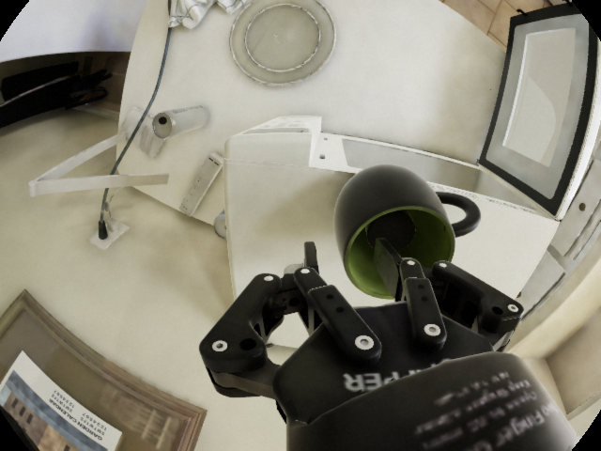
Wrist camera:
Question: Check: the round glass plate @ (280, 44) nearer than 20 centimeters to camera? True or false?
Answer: false

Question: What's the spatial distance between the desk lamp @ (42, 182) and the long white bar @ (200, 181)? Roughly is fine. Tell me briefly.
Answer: I'd say 40 centimeters.

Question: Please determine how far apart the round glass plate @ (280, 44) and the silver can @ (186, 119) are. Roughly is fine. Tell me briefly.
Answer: ~26 centimeters

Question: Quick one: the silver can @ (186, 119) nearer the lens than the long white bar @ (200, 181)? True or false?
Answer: true

